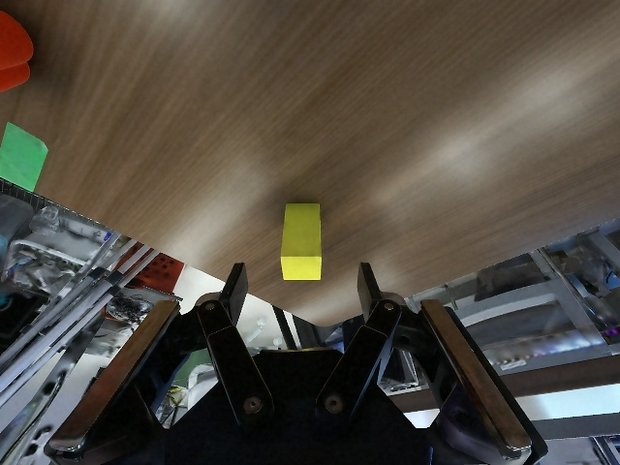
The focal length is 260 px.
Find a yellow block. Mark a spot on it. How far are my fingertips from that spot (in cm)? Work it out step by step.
Where the fingertips would meet: at (302, 267), depth ≈ 17.9 cm
Yellow block: at (297, 262), depth ≈ 18.6 cm
Forward = object depth − fingertip depth = 18.6 − 17.9 = 0.7 cm
Right of the fingertips ≈ -0.4 cm
Down from the fingertips ≈ -0.3 cm
Straight-line distance = √(forward² + right² + down²) = √(0.7² + (-0.4)² + (-0.3)²) = 0.9 cm
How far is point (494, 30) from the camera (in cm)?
13.7
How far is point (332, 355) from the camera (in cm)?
10.4
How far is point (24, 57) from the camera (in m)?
0.134
